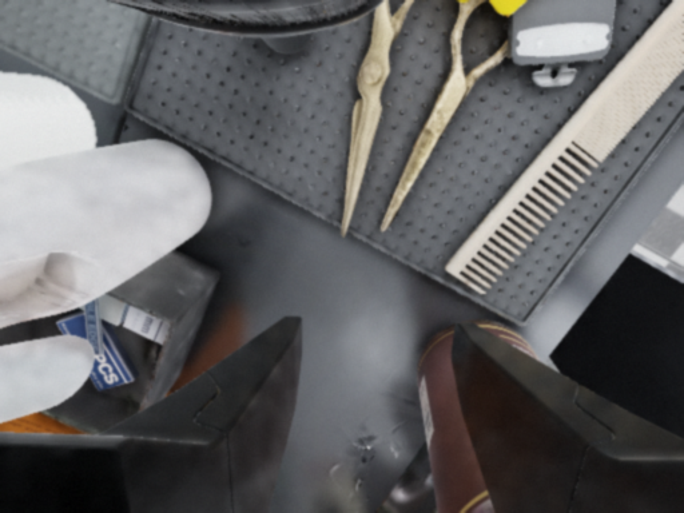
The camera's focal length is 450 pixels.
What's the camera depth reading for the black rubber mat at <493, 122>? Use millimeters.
228 millimetres
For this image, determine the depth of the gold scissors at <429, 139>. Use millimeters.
225 millimetres
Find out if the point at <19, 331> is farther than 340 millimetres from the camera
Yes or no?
no
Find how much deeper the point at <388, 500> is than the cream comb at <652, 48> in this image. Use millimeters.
104 millimetres
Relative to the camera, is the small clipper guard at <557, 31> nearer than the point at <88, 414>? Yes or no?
yes
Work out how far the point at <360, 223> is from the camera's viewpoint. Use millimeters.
249 millimetres
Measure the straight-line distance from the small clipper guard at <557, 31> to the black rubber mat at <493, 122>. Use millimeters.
47 millimetres
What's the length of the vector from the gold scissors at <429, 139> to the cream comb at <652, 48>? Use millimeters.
108 millimetres
